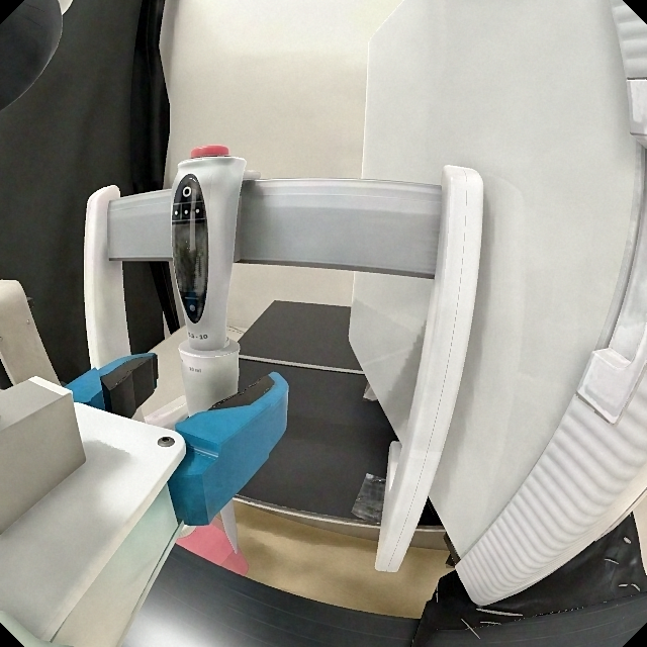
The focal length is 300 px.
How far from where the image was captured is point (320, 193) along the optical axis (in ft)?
0.52

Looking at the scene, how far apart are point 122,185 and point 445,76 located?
84.3 cm

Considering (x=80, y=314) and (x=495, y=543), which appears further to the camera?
(x=80, y=314)

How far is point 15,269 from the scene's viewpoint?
1.363 feet

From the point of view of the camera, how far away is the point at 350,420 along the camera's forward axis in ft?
1.20

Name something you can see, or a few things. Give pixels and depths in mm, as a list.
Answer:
- white pipette [208, 257]: 140 mm

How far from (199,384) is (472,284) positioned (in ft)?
0.51

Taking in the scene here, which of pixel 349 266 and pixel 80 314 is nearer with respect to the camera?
pixel 349 266

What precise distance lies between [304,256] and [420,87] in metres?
0.17

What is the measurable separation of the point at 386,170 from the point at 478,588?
34.8 centimetres

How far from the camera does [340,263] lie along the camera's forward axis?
16.6 centimetres

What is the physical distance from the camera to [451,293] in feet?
0.46

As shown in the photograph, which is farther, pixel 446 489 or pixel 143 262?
pixel 143 262

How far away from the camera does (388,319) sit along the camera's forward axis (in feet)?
0.95

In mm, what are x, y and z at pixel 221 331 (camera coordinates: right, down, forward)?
(-57, 4, 164)

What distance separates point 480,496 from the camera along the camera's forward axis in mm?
145

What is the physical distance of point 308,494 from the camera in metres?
0.26

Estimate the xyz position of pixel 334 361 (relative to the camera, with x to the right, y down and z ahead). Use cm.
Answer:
(1.7, 6.2, 49.0)
